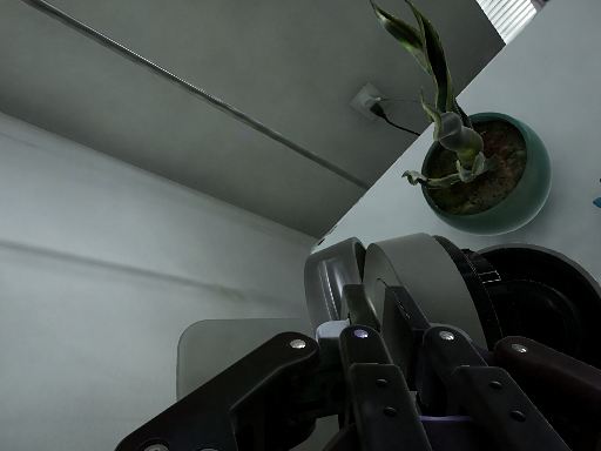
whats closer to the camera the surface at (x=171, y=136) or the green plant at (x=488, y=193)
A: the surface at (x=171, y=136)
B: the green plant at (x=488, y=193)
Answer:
B
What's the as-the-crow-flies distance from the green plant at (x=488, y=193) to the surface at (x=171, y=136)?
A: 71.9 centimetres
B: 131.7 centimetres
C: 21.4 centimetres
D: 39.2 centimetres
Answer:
A
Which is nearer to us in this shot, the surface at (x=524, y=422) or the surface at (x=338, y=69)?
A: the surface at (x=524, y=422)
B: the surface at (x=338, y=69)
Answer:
A
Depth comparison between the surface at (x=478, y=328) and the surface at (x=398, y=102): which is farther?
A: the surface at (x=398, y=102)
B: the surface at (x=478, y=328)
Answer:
A
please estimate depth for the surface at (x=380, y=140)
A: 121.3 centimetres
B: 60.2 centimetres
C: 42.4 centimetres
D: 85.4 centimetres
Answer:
A
